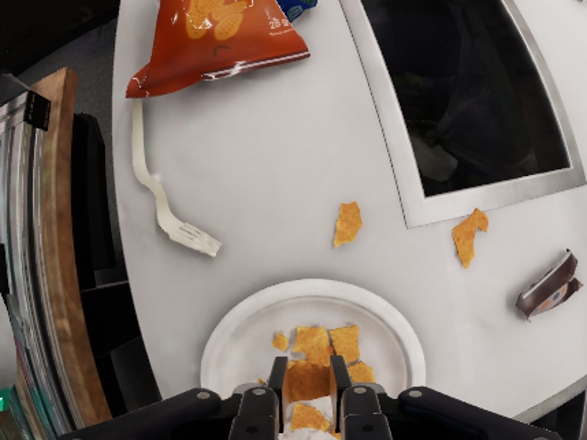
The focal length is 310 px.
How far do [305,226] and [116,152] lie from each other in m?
0.159

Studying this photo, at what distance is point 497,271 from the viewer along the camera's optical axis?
0.192 metres

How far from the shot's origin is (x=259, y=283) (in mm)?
203

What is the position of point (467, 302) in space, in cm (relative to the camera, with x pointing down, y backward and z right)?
(5.9, -19.2, 12.2)

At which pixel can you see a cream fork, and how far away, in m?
(138, 161), 0.207 m

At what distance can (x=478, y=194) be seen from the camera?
0.641 ft

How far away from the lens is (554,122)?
19.8 centimetres

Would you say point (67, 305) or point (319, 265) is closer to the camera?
point (319, 265)

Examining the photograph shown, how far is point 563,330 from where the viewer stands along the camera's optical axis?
183mm

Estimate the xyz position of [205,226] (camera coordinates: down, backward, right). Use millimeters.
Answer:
(4, -208, -60)

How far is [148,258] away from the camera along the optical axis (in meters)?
0.209

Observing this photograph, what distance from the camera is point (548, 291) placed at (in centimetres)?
17.4

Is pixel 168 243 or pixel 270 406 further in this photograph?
pixel 168 243

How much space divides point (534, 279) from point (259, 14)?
0.280 metres

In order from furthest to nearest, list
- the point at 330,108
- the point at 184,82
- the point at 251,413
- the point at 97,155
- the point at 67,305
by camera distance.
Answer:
the point at 97,155 → the point at 67,305 → the point at 330,108 → the point at 184,82 → the point at 251,413

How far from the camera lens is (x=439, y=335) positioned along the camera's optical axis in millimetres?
192

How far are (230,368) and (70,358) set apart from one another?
0.217m

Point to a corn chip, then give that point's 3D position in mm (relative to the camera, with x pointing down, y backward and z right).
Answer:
[303, 377], at (76, -137, 4)

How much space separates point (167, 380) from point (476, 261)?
0.244m

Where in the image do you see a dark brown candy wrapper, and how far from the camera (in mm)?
(542, 293), 174 mm
